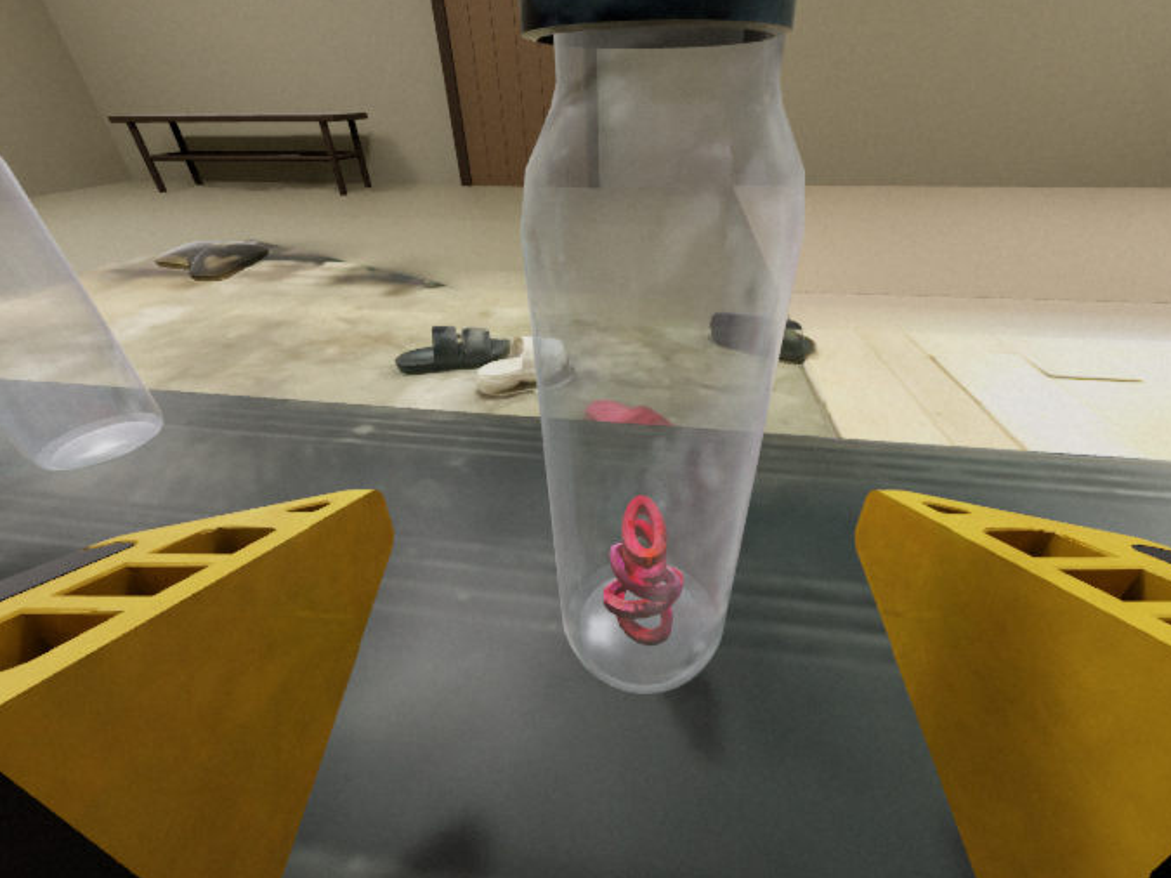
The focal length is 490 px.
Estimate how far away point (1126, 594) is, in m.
0.063
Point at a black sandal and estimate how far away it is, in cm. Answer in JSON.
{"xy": [453, 354], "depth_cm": 114.1}
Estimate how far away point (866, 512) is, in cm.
9.6
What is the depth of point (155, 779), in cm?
5.1
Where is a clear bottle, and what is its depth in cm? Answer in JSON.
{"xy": [665, 479], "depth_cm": 8.1}
